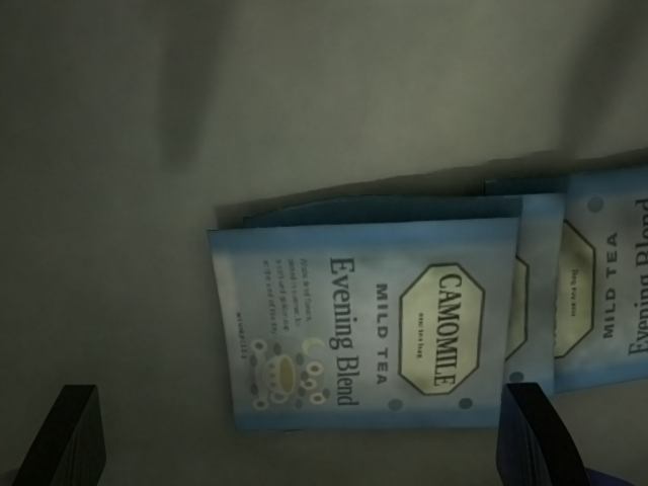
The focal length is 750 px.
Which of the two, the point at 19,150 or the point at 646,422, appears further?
the point at 646,422

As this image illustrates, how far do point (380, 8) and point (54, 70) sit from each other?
0.079 metres

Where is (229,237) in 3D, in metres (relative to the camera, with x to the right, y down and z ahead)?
(-0.024, -0.001, 0.190)

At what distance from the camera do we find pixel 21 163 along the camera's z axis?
184 millimetres

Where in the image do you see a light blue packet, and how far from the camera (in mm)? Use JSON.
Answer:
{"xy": [304, 299], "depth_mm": 195}

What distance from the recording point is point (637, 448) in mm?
231

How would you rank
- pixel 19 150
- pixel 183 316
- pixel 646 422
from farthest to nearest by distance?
pixel 646 422 → pixel 183 316 → pixel 19 150

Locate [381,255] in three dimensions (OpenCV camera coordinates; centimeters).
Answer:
(1.5, 0.3, 19.1)

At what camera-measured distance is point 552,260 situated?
19.7 centimetres

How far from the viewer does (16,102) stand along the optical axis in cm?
17.8

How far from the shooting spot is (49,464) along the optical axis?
0.132 metres

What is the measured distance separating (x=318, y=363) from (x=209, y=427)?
4.2cm

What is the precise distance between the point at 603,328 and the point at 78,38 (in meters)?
0.157

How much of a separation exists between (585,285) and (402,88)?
0.074 meters

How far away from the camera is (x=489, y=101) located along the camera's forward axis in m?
0.186

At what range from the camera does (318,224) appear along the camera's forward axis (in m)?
0.193

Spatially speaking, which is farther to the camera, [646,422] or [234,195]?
[646,422]

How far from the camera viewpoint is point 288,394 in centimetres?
20.9
